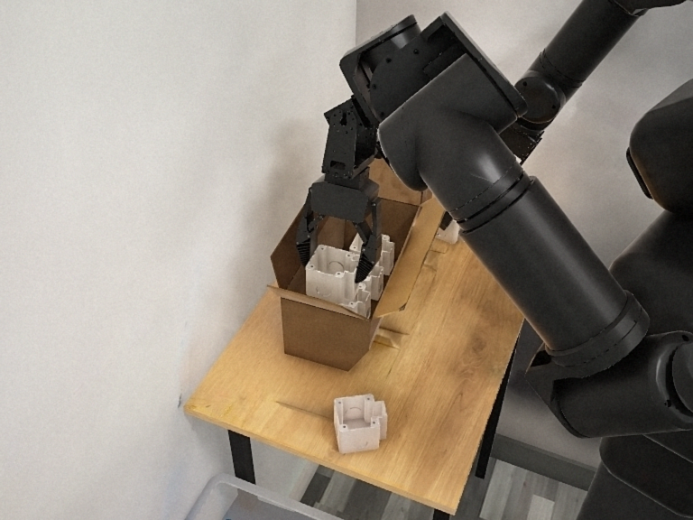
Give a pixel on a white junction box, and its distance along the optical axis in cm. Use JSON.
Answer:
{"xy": [334, 270], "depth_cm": 112.4}

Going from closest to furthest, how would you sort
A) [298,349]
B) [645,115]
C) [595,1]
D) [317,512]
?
1. [645,115]
2. [595,1]
3. [298,349]
4. [317,512]

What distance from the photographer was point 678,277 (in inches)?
28.48

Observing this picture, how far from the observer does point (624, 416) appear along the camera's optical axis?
67.9 cm

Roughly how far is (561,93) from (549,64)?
4.4 centimetres

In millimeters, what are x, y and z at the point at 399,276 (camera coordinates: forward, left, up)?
(1112, -77, -24)

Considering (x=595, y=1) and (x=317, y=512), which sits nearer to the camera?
(x=595, y=1)

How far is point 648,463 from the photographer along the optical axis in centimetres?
91.6

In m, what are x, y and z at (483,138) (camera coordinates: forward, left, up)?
(0.648, -0.116, 0.103)

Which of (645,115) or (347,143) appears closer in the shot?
(645,115)

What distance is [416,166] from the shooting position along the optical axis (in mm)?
684

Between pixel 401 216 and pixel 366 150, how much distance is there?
0.252 meters

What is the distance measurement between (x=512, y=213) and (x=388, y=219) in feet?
2.181

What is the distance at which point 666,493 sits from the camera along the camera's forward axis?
920 mm

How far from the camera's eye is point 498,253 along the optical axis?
655 millimetres

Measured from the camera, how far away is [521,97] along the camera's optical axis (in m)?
0.665

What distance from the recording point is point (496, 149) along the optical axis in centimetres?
64.7
